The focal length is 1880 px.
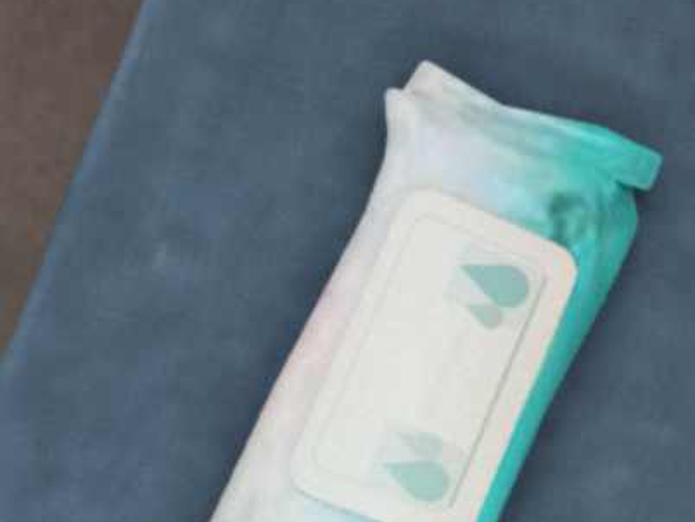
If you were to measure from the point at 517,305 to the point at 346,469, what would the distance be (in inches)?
3.00

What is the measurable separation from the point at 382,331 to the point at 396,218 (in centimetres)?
3.8

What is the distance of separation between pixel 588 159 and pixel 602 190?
0.050 ft

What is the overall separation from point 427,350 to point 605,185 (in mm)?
92

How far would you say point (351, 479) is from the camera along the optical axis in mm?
589

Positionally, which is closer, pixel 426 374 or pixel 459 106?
pixel 426 374

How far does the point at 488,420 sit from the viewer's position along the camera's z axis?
1.948ft

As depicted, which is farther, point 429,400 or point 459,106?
point 459,106

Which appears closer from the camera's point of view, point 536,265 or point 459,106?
point 536,265

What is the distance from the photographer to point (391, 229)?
2.003 ft

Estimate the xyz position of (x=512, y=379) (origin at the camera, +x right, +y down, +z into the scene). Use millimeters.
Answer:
(52, 37, 597)

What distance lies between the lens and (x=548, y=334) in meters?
0.601

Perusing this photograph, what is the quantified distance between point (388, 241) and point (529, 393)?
6.7cm

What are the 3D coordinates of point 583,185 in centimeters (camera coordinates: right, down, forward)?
(7.9, -2.5, 63.1)

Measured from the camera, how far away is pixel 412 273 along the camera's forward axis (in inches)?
23.87

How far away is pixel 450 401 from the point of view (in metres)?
0.595

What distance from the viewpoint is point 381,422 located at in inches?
23.36

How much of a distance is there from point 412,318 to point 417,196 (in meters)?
0.041

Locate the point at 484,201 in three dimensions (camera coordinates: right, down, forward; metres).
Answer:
(0.045, -0.020, 0.618)

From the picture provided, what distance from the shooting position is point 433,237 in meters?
0.610

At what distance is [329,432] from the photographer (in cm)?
59.3
